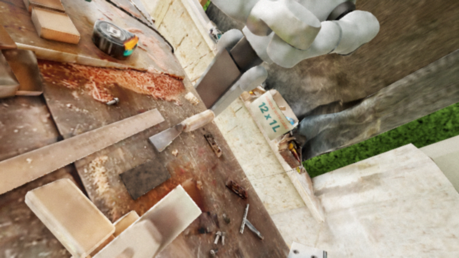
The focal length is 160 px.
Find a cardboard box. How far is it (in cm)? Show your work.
Location: (269, 125)
Endpoints: (262, 95), (285, 132)
Apparent size = √((285 - 262)² + (132 - 95)²) = 44 px
True size ≈ 36.3 cm
Distance = focal length × true size / apparent size = 160 × 36.3 / 44 = 132.0 cm
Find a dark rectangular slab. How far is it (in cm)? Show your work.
Location: (149, 170)
Endpoints: (126, 187), (164, 165)
Apparent size = √((164 - 126)² + (187 - 165)²) = 44 px
True size ≈ 8.0 cm
Distance = focal length × true size / apparent size = 160 × 8.0 / 44 = 29.1 cm
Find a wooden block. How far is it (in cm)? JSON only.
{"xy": [48, 30], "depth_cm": 28.0}
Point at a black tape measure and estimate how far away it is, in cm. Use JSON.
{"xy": [106, 35], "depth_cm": 34.4}
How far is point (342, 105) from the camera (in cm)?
127.1
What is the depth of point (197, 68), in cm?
191.1
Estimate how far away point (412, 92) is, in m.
1.033
